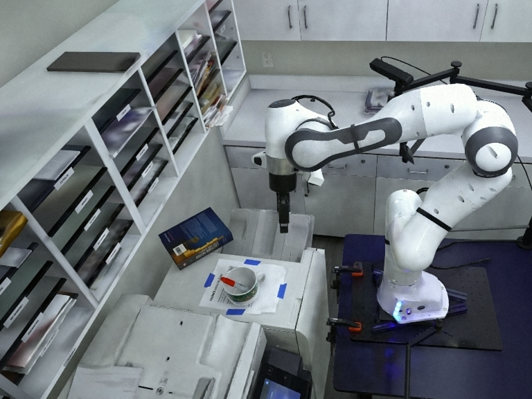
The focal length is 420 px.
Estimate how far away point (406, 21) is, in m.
2.082
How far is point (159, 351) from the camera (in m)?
1.273
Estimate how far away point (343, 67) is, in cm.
266.7
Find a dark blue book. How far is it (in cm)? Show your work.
Pixel: (197, 238)
Endpoints: (169, 252), (222, 221)
Size in pixels = √((222 − 169)² + (252 − 221)²) = 61 px
Physical size ≈ 24.2 cm
Depth = focal length × physical size ÷ size in pixels = 420 × 24.2 ÷ 61 = 166.6 cm
